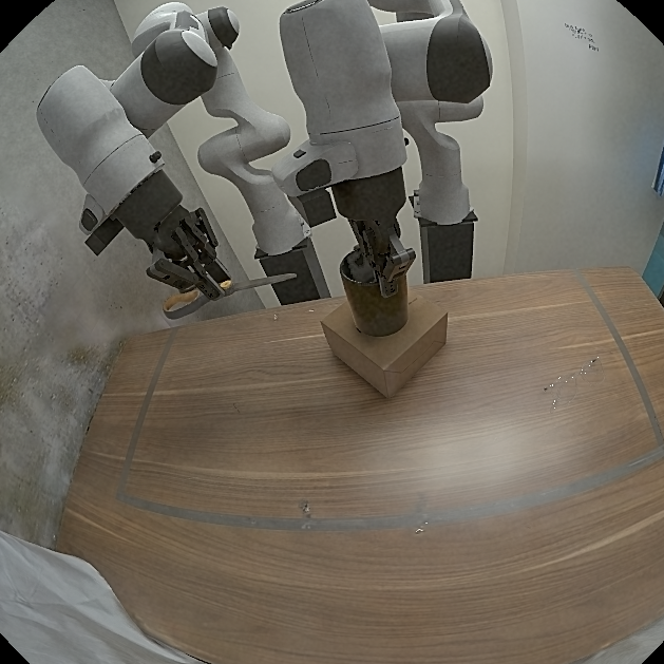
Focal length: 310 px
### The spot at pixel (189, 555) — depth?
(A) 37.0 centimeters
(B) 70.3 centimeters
(A)

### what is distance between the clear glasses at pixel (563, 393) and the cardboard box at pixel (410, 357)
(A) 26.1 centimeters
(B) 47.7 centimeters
(A)

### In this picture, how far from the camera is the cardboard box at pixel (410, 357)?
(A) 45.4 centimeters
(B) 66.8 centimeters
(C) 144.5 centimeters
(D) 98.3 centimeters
(A)

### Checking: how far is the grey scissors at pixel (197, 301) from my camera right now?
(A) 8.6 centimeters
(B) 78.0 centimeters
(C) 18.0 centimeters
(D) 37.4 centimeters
(D)

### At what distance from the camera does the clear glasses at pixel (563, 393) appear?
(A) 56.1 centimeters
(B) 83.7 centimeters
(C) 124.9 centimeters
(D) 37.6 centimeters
(D)

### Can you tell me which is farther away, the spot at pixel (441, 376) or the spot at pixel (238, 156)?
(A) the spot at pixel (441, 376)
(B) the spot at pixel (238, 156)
(B)

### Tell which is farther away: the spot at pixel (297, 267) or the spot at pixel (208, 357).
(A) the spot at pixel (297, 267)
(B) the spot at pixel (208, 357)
(A)

